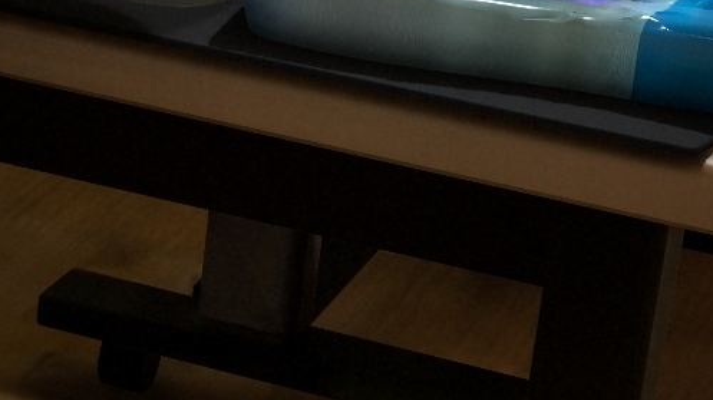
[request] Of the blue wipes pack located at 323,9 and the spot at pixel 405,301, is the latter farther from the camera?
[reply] yes
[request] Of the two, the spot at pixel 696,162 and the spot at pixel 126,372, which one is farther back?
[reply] the spot at pixel 126,372
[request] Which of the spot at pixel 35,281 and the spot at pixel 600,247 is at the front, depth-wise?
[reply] the spot at pixel 600,247
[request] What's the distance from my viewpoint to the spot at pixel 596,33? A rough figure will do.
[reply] about 1.5 meters
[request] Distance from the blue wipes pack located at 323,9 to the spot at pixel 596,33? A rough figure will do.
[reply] about 0.1 meters
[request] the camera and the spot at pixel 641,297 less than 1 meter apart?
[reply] no
